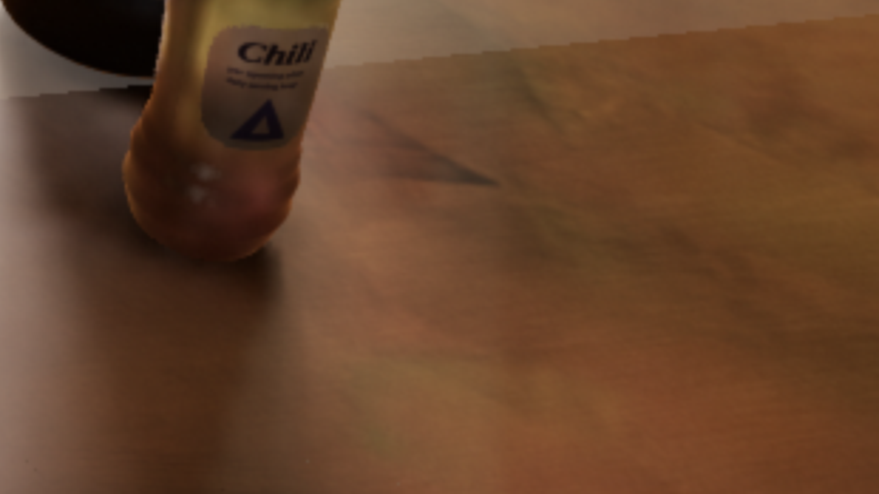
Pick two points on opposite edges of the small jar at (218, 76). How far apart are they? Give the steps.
Physical span ≈ 4.1 cm
Endpoints: (156, 59), (311, 103)
Apparent span = sqrt((311 - 156)^2 + (103 - 59)^2) = 161 px
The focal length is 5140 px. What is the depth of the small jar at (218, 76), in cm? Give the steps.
Distance from the camera = focal length * physical span / apparent span = 5140 * 4.1 / 161 = 130.9 cm
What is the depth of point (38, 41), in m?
1.377
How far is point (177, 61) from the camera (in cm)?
129.4
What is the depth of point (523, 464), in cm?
126.8
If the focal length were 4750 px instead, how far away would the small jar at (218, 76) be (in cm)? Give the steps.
Distance from the camera = focal length * physical span / apparent span = 4750 * 4.1 / 161 = 121.0 cm
